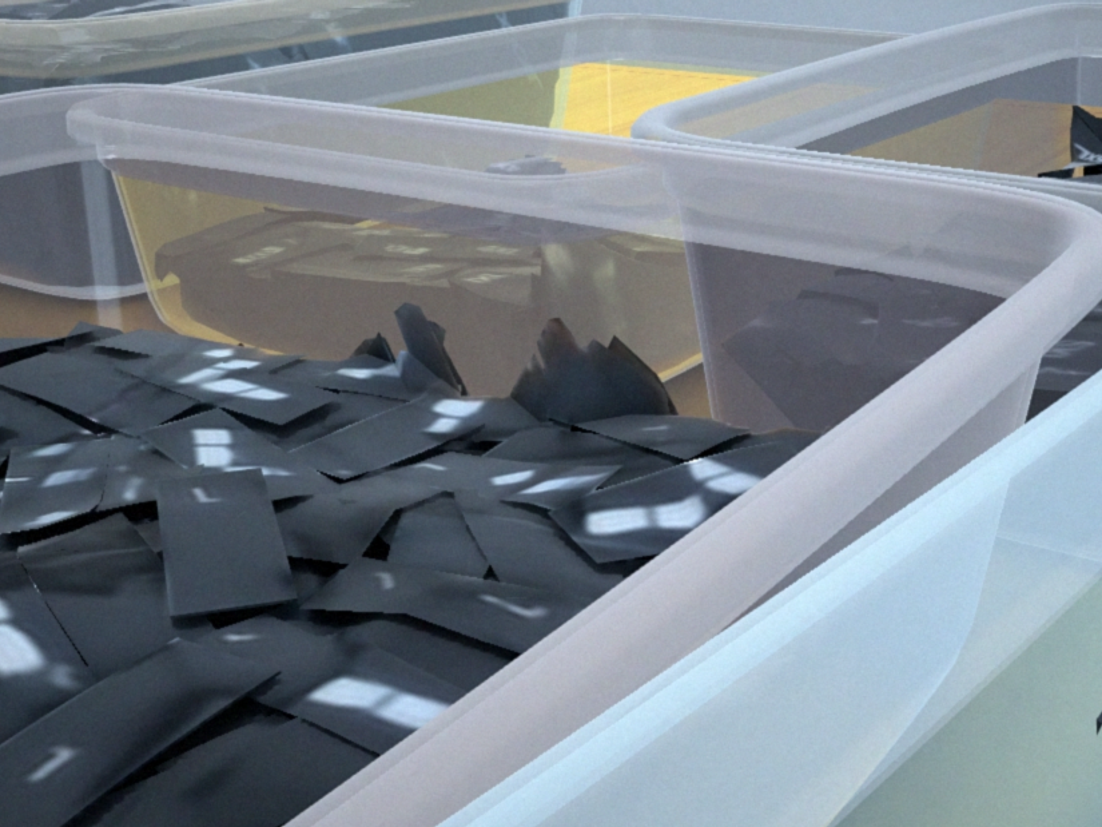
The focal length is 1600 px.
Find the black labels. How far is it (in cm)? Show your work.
Pixel: (190, 410)
Opposite edges: (10, 388), (548, 408)
Apparent span = √((548 - 10)² + (408 - 388)²) = 538 px
True span ≈ 6.9 cm
Distance = focal length · true span / apparent span = 1600 · 6.9 / 538 = 20.5 cm
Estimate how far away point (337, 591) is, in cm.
14.5
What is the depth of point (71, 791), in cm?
11.3
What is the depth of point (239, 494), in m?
0.16
